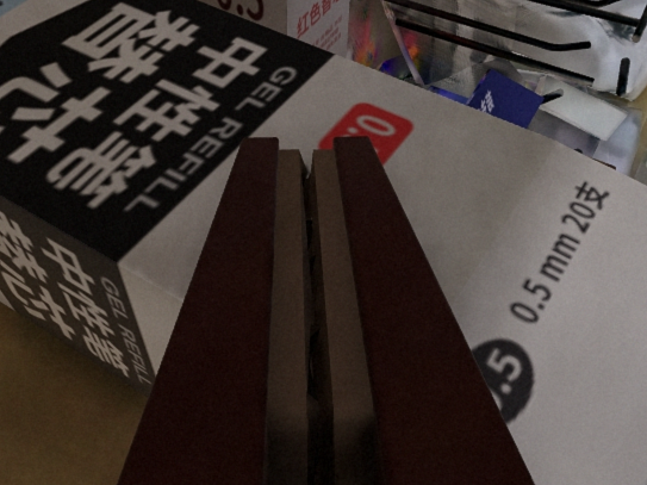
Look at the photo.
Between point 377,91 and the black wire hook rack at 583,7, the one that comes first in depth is point 377,91.
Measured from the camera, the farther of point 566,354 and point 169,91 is point 169,91.
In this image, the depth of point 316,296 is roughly forty-seven millimetres.
